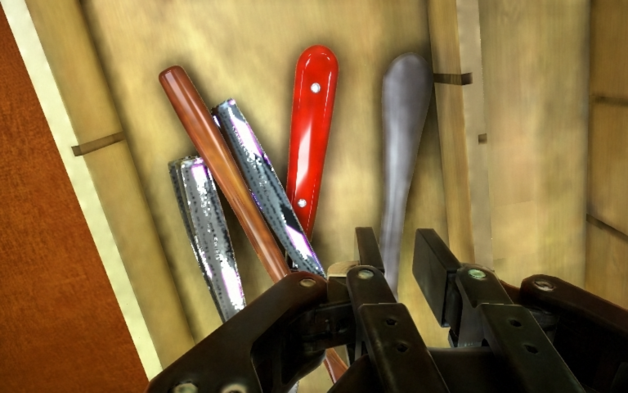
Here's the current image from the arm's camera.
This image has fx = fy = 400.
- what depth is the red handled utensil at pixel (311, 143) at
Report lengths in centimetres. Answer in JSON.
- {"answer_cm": 16.9}
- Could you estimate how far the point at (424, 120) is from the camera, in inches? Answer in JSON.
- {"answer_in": 6.7}
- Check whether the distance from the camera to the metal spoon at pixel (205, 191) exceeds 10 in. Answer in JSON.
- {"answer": false}
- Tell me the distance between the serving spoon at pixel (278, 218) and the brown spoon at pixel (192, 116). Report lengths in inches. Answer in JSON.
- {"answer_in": 2.2}
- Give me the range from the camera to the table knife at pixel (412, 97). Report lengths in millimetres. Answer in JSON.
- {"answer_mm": 164}
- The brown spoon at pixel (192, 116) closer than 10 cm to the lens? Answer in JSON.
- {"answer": false}
